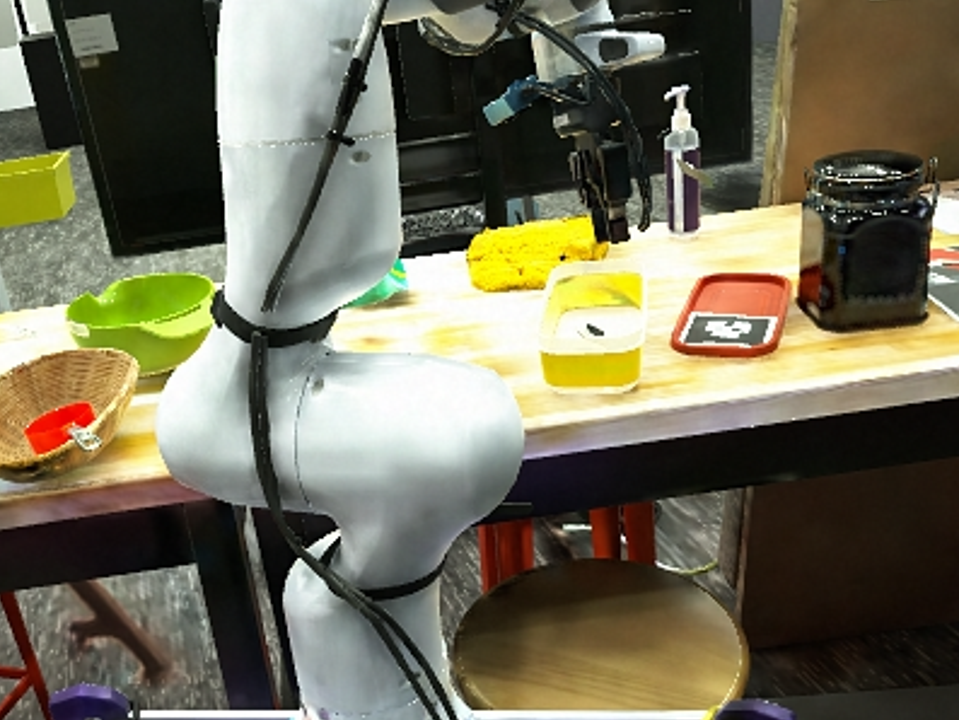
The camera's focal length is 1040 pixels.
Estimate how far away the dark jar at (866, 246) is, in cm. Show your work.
Physical span ≈ 19.5 cm
Opposite edges: (861, 330), (873, 150)
Apparent span = sqrt((873 - 861)^2 + (330 - 150)^2) = 180 px
Depth = focal length * physical span / apparent span = 1040 * 19.5 / 180 = 112.7 cm
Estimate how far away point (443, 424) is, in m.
0.617
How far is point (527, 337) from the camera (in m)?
1.257
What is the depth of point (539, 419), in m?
1.061
